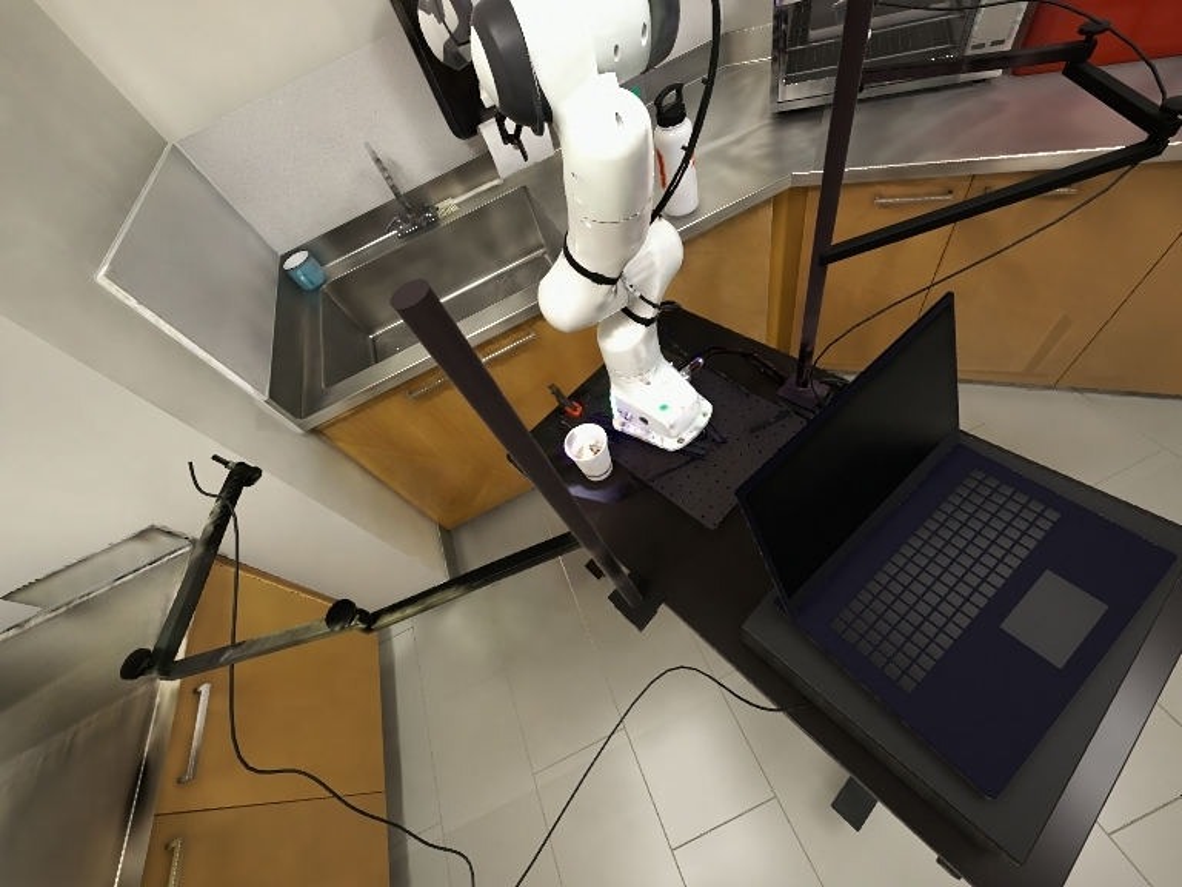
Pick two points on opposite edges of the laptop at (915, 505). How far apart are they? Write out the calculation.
True span ≈ 44.8 cm
Edges: (823, 406), (1083, 684)
Span in pixels = sqrt((1083 - 823)^2 + (684 - 406)^2) = 381 px
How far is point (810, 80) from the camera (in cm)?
128.8
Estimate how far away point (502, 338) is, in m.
1.294
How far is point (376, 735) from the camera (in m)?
1.387
